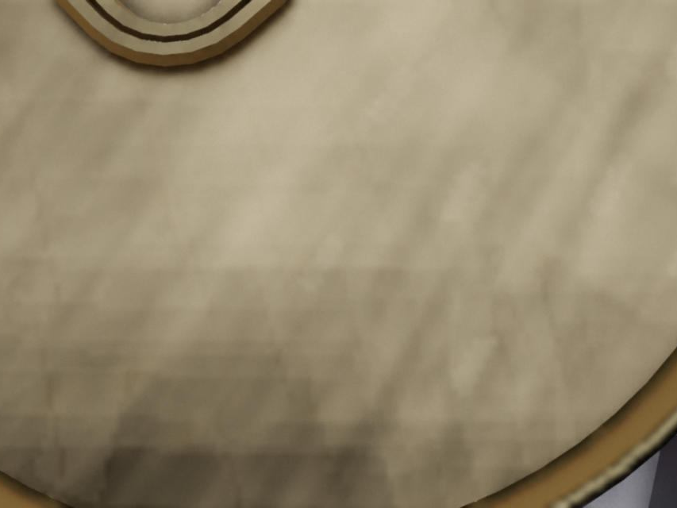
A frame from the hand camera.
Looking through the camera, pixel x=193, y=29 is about 0.075 m away.
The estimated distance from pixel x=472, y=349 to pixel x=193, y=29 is 0.033 m.
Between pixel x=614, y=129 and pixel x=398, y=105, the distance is 0.017 m.
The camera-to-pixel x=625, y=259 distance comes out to 0.072 m.
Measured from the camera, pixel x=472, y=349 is 0.070 m away.
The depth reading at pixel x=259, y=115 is 0.075 m.
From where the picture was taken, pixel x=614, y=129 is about 0.075 m away.
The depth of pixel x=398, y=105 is 0.075 m.
